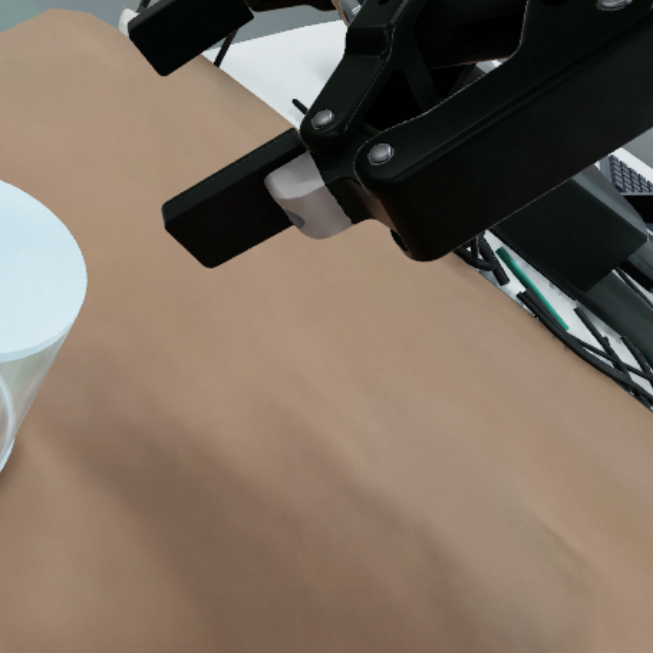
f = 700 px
> Estimate the true distance between the spot at pixel (85, 33) and the spot at pixel (580, 579).
Around 0.515 meters
> Estimate the true distance between the spot at pixel (277, 193) and the spot at pixel (190, 204).
Around 0.021 meters
> Estimate the true distance between the spot at pixel (270, 221) and the spot at pixel (525, 193).
Around 0.055 meters
